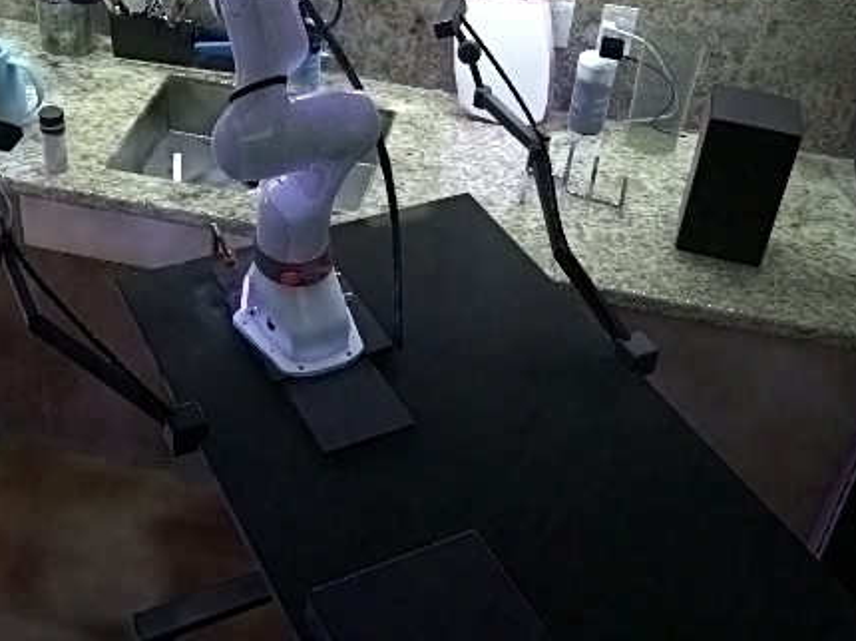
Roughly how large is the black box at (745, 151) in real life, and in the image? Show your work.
Real size ≈ 32.2 cm
Edges: (717, 258), (762, 91)
Size in pixels = √((762 − 717)² + (258 − 91)²) = 173 px
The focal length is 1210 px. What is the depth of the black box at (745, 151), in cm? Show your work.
Distance = focal length × real size / size in pixels = 1210 × 32.2 / 173 = 225.2 cm
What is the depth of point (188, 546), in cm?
268.6
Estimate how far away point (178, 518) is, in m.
2.75
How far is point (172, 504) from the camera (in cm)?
277.7
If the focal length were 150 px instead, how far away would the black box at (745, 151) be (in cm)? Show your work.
Distance = focal length × real size / size in pixels = 150 × 32.2 / 173 = 27.9 cm
